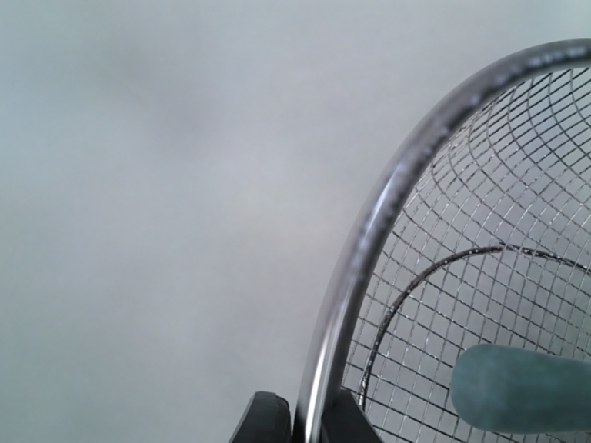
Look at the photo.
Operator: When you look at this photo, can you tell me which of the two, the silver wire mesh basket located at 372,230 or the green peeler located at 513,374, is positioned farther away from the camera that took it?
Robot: The green peeler
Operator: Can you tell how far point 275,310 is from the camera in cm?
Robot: Approx. 22 cm
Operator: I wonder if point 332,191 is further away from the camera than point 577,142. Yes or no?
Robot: No
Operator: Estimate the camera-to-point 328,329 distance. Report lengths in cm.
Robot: Approx. 11 cm
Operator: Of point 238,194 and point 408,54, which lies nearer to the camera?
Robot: Point 238,194
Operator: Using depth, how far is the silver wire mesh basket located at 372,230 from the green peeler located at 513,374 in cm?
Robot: Approx. 9 cm
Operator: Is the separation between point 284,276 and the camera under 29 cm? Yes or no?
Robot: Yes
